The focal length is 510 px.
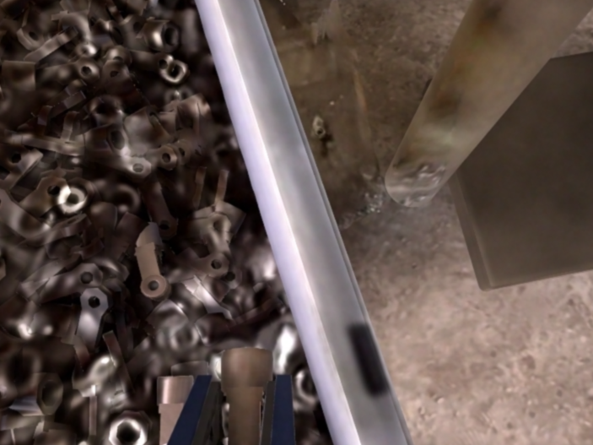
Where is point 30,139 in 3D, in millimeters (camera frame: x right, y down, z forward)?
(-111, -35, 213)

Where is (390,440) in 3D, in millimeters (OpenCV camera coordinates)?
(25, 59, 138)

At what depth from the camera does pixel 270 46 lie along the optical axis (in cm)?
17.2

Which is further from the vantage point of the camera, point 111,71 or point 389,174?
point 389,174

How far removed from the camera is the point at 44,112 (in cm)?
22.0

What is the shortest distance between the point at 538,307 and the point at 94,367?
2.527 ft

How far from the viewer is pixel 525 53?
43.7 centimetres

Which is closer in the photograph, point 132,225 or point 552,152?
point 132,225

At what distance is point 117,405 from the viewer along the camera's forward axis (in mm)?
196

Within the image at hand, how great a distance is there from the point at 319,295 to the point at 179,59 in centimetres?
17.5

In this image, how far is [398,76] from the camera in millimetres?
918

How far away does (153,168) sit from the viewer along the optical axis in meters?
0.240

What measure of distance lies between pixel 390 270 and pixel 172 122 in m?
0.622

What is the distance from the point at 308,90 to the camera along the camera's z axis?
2.974 feet

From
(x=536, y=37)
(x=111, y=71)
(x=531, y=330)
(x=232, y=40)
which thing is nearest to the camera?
(x=232, y=40)

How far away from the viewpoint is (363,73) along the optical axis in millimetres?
918

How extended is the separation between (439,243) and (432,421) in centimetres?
27.5
